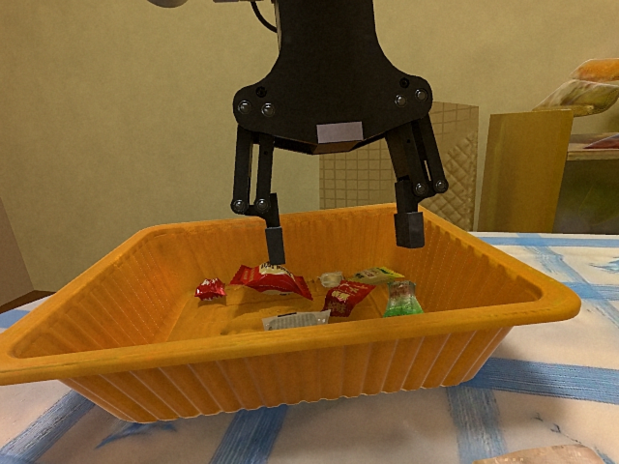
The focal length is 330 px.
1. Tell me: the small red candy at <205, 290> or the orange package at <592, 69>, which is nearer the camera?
The small red candy
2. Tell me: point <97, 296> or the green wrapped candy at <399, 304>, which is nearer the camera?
Point <97, 296>
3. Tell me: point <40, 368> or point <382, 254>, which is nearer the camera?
Point <40, 368>
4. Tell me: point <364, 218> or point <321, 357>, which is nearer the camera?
Point <321, 357>
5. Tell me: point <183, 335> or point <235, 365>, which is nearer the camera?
Point <235, 365>
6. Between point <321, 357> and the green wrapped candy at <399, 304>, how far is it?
About 4.3 inches
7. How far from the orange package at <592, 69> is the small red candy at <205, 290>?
About 43.7 inches
